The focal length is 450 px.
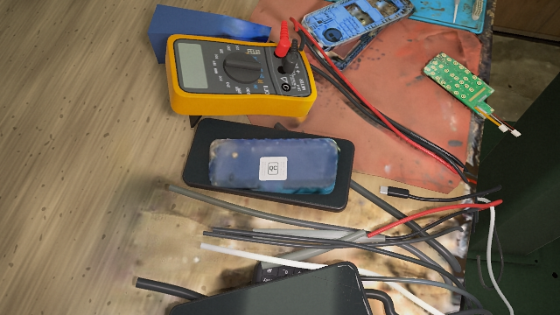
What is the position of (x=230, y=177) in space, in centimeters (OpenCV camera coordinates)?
(-4.8, 1.9, 43.2)

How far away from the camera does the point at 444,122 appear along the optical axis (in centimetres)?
47.5

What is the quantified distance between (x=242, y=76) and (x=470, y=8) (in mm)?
312

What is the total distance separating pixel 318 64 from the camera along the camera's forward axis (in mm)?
512

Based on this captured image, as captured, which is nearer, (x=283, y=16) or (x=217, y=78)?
(x=217, y=78)

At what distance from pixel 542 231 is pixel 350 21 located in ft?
1.854

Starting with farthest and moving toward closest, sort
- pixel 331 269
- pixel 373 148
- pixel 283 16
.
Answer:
pixel 283 16 > pixel 373 148 > pixel 331 269

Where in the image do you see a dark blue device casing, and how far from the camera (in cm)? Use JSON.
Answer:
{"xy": [249, 162], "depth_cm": 43.8}

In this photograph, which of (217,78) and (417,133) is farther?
(417,133)

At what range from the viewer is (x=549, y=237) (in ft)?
2.715

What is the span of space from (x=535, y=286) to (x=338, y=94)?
0.714m

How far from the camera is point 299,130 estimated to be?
473 millimetres

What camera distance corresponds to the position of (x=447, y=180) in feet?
1.457

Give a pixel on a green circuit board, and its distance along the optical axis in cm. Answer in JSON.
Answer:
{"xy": [451, 73], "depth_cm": 49.1}

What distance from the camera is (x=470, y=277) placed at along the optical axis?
931 mm

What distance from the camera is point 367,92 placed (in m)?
0.494

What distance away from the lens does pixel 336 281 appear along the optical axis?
38.0 centimetres

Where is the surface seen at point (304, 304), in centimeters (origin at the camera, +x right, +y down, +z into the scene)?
(2.1, 12.3, 37.1)

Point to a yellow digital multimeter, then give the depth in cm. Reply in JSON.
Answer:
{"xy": [251, 73], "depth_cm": 43.7}

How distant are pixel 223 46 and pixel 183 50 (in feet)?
0.136

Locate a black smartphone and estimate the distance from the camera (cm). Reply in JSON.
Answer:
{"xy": [222, 129], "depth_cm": 46.3}
